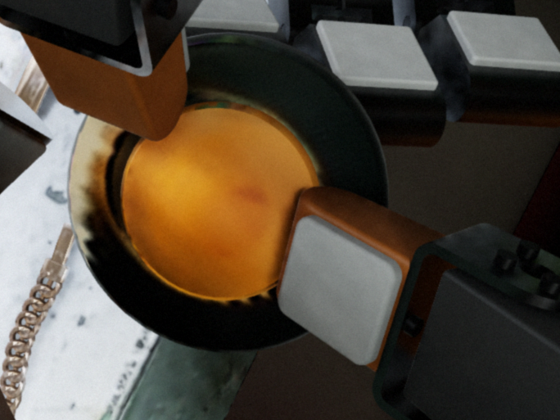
**Question:** Am I right that the chain bracelet near (61, 253) is closer to the camera than point (494, 357), or not?
Options: No | Yes
**Answer:** No

**Question:** Please determine how far apart the chain bracelet near (61, 253) and point (336, 195) are.
Options: 3 inches | 6 inches
**Answer:** 6 inches

**Question:** Is the camera closer to point (122, 119) than to point (493, 10)?
Options: Yes | No
**Answer:** Yes

**Question:** From where this photo was taken, how far away is point (336, 195)?
Options: 7 inches | 12 inches | 20 inches
**Answer:** 7 inches

**Question:** Compute the depth of point (498, 253) in camera coordinates.
Options: 8 inches | 12 inches | 6 inches | 4 inches
**Answer:** 6 inches

**Question:** Estimate how far from the lens point (183, 86) is.
Options: 14 inches | 5 inches | 10 inches | 7 inches
**Answer:** 7 inches

